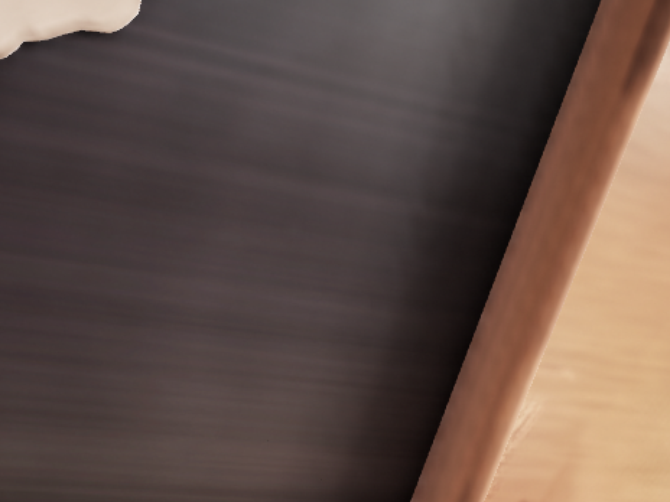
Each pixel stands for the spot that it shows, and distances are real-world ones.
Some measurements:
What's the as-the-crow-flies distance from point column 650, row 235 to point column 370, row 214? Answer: 5.2cm
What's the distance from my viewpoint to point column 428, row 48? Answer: 20.5cm
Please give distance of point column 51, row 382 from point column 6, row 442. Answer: 1.3cm
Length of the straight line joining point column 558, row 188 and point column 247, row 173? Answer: 6.0cm
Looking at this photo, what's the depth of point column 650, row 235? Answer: 21.5cm
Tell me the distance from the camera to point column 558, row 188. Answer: 21.6cm
